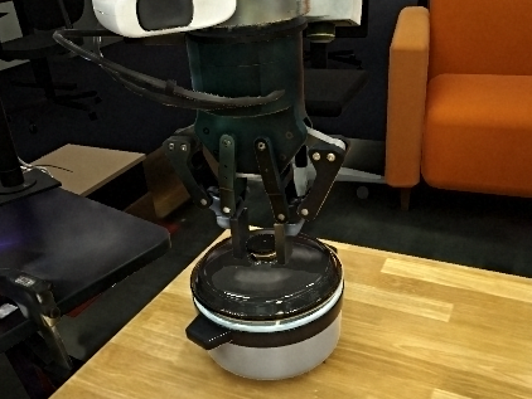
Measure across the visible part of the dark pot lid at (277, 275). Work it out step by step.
Actual size ≈ 12.5 cm
Edges: (190, 275), (344, 275)
Size in pixels = 344 - 190 = 154 px
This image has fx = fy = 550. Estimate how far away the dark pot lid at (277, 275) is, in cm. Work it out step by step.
Depth = focal length * actual size / size in pixels = 550 * 12.5 / 154 = 44.6 cm
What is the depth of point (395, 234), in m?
2.026
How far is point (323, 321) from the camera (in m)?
0.420
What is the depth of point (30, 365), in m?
0.554
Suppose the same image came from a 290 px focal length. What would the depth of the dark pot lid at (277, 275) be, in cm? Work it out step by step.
Depth = focal length * actual size / size in pixels = 290 * 12.5 / 154 = 23.5 cm
